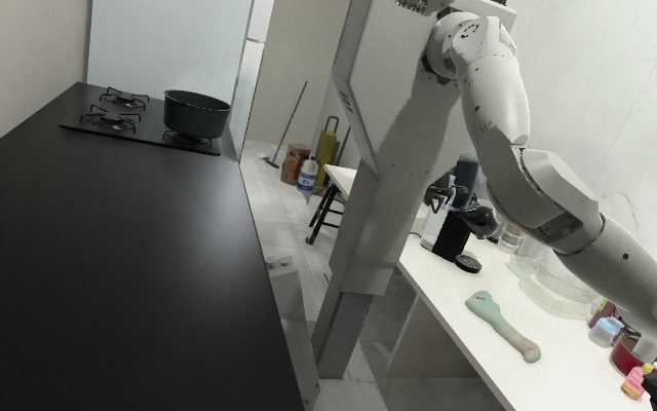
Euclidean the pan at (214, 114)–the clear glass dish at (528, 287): 1.31 m
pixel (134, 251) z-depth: 0.77 m
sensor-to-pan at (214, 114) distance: 1.33 m
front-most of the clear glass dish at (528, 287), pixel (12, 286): Pixel (12, 286)
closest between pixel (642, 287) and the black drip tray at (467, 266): Pixel (642, 287)
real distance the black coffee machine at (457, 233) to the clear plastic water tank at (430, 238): 0.11 m
